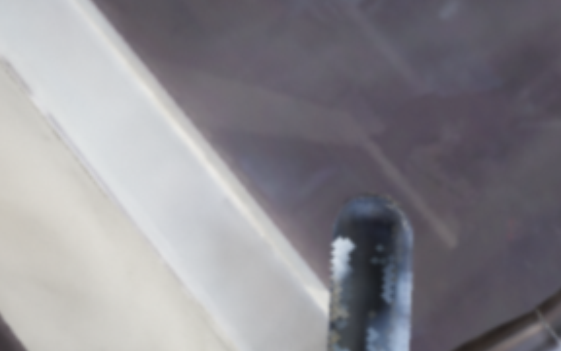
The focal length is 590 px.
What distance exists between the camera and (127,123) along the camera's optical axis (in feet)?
1.089

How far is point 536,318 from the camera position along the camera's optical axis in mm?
184

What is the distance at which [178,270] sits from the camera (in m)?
0.319

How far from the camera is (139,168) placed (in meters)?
0.329

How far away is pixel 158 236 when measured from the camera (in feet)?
1.062

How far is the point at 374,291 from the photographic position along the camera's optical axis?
14.1 cm

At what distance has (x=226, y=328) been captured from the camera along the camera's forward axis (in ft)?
1.004

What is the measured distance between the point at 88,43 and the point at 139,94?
0.040 meters

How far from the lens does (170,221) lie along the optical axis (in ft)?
1.052

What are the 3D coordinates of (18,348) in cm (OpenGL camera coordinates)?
(-8.7, -6.0, -22.3)

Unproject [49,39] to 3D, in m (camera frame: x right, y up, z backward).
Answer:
(-0.116, 0.069, -0.353)

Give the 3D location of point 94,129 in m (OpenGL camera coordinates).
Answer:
(-0.093, 0.022, -0.341)

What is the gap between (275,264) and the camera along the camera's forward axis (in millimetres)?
294
